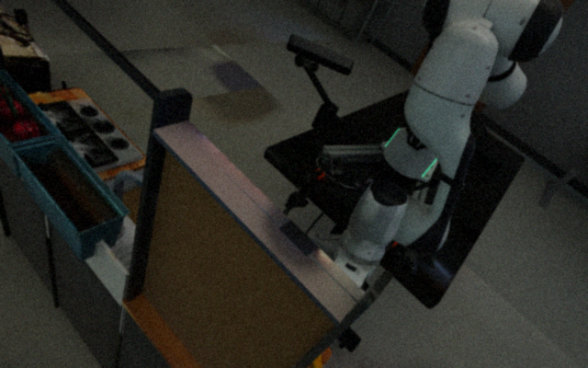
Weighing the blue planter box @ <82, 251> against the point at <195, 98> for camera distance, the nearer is the blue planter box @ <82, 251>.
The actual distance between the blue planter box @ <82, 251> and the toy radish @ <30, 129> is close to 302 mm.
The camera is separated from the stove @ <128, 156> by 1022 mm.
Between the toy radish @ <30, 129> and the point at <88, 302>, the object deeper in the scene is the point at <88, 302>.
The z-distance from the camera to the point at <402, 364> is 1552 mm.
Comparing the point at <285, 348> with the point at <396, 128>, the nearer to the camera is the point at <285, 348>.
